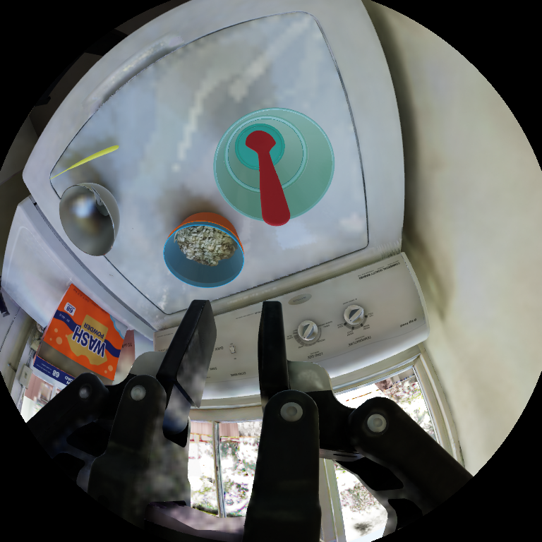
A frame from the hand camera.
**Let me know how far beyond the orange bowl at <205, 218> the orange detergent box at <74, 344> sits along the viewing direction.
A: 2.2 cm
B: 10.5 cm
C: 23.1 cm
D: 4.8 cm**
D

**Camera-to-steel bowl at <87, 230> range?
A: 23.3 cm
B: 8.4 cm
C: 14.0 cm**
A

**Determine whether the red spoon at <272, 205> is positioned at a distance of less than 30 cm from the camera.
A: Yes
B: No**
A

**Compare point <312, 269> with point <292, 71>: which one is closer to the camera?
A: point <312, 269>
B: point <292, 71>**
B

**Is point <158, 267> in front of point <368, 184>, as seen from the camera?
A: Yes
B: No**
B

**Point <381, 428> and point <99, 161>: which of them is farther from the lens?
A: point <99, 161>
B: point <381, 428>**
A

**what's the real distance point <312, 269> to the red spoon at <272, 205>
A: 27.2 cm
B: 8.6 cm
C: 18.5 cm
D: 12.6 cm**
A

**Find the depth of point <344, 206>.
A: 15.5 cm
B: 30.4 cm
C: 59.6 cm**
B

